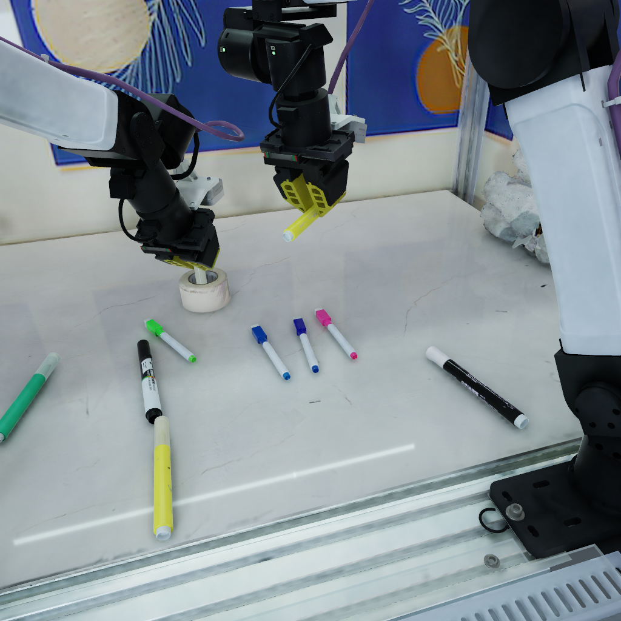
From the lens, the black pen @ (x=464, y=375) is about 583 mm away.
From the lens, the yellow pen @ (x=165, y=484) is about 466 mm away.
From the lens, the point at (x=299, y=551) is about 430 mm away.
From the lens, the green pen @ (x=31, y=388) is about 587 mm away.
